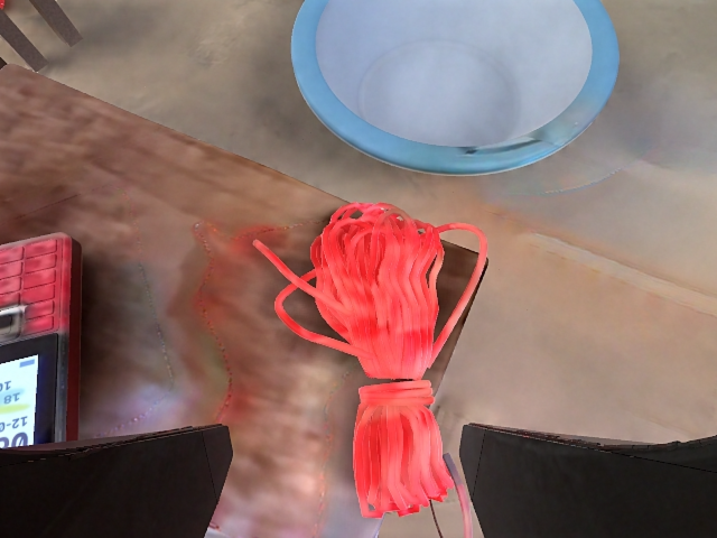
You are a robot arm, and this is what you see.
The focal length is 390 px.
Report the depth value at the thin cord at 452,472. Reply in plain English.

The thin cord at 452,472 is at a depth of 0.153 m.

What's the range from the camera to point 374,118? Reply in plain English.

Point 374,118 lies at roughly 0.610 m from the camera.

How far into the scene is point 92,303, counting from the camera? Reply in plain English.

The depth of point 92,303 is 0.197 m.

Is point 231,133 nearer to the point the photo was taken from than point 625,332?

no

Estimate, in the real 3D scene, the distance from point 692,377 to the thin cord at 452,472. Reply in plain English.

Taking depth into account, point 692,377 and the thin cord at 452,472 are 0.477 m apart.

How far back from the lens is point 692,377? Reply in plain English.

Point 692,377 appears at a camera distance of 0.460 m.

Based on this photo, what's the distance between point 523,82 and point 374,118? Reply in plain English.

The segment joining point 523,82 and point 374,118 has a length of 0.238 m.

